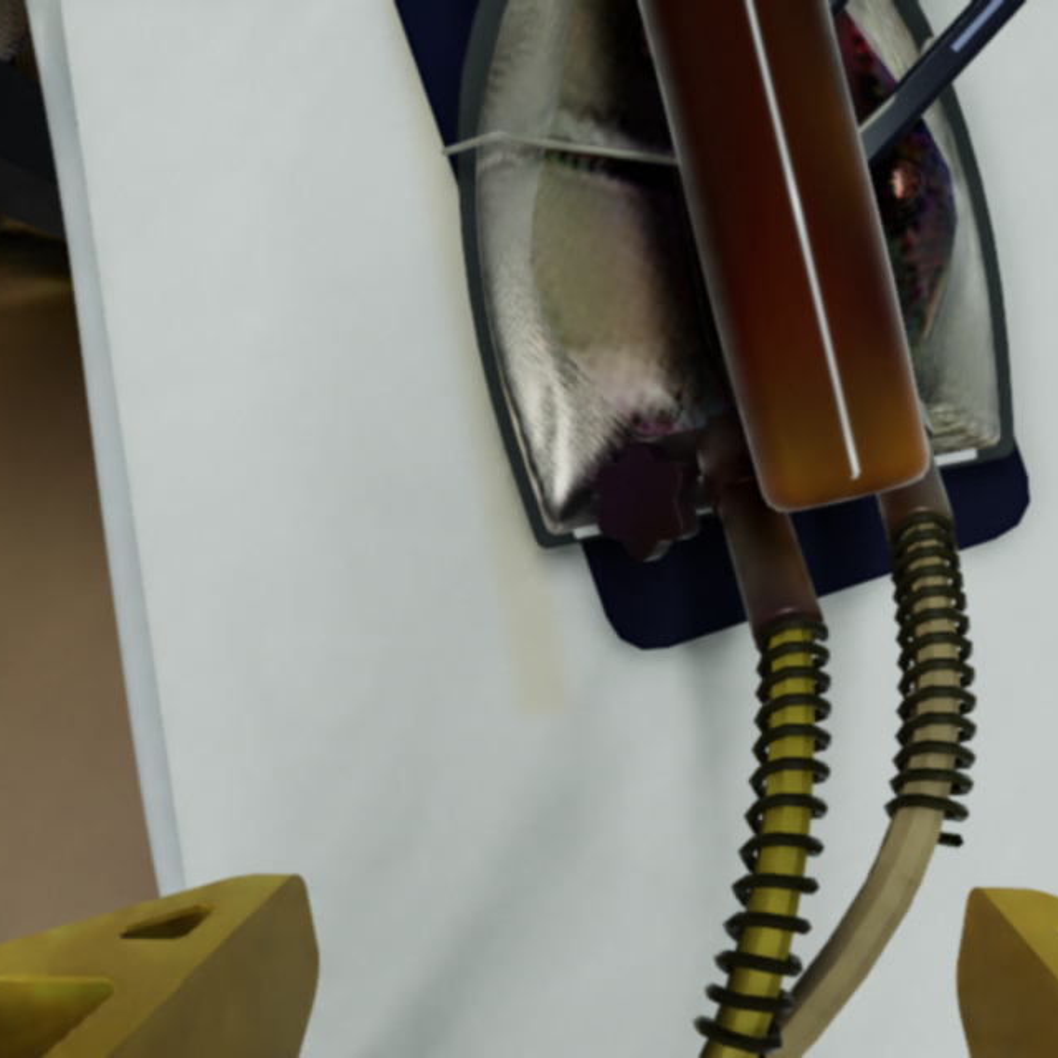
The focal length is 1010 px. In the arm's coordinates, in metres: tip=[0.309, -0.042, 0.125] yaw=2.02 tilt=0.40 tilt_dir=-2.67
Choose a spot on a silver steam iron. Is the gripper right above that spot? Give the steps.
Silver steam iron: pixel (688, 199)
Going straight down, the gripper lands at: (656, 636)
Gap right in the picture ≈ 0.007 m
Gap up in the picture ≈ 0.089 m
Picture right, in the arm's axes = (cos(yaw), sin(yaw)) = (cos(2.02), sin(2.02)) = (-0.434, 0.901)
Picture up, in the arm's axes = (-sin(yaw), cos(yaw)) = (-0.901, -0.434)
Move = gap right · picture right + gap up · picture up = 0.007 · (-0.434, 0.901) + 0.089 · (-0.901, -0.434) = (-0.083, -0.032) m
Goal = tip + move = (0.309, -0.042) + (-0.083, -0.032) = (0.226, -0.074) m
Distance to move = √((-0.083)² + (-0.032)²) = 0.089 m
Lined up (within 0.02 m)? 0.089 ≥ 0.02, so no
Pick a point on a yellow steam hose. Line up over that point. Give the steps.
Yellow steam hose: pixel (776, 837)
Going straight down, the gripper lands at: (656, 636)
Gap right in the picture ≈ 0.020 m
Gap up in the picture ≈ -0.013 m
Picture right, in the arm's axes = (cos(yaw), sin(yaw)) = (cos(2.02), sin(2.02)) = (-0.434, 0.901)
Picture up, in the arm's axes = (-sin(yaw), cos(yaw)) = (-0.901, -0.434)
Move = gap right · picture right + gap up · picture up = 0.020 · (-0.434, 0.901) + (-0.013) · (-0.901, -0.434) = (0.003, 0.024) m
Goal = tip + move = (0.309, -0.042) + (0.003, 0.024) = (0.312, -0.018) m
Distance to move = √(0.003² + 0.024²) = 0.024 m
Lined up before moving (within 0.02 m)? 0.024 ≥ 0.02, so no
